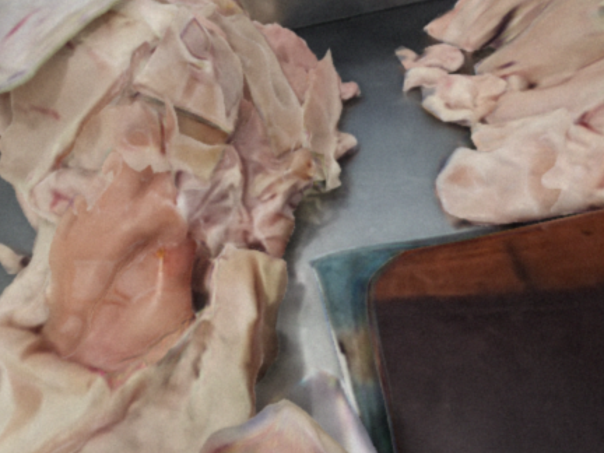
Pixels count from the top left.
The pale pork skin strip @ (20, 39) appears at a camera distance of 0.154 m.
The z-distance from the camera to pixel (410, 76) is 0.293 m.
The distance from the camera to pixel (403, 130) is 0.272 m.
